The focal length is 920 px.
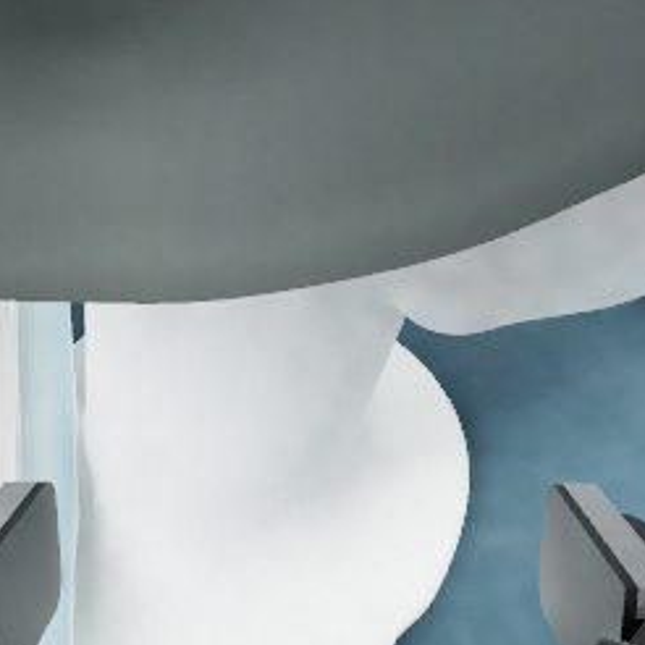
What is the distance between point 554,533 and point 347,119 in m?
0.088

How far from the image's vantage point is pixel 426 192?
0.257ft

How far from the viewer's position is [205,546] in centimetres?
22.1

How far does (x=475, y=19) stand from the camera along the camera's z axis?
2.72 inches

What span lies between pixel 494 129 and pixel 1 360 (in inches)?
7.25

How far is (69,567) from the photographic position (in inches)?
8.31

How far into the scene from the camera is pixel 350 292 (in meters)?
0.161

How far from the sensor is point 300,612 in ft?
0.755

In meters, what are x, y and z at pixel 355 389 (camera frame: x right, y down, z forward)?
(0.007, 0.014, 0.192)

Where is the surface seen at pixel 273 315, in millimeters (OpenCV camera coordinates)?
(-9, -1, 160)

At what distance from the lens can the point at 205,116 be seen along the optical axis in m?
0.075

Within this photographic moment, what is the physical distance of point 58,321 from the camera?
0.826 feet

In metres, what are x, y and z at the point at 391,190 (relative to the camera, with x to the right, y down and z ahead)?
(0.006, -0.011, 0.079)

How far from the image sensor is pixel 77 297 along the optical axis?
0.085 meters

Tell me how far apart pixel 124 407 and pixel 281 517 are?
50 mm
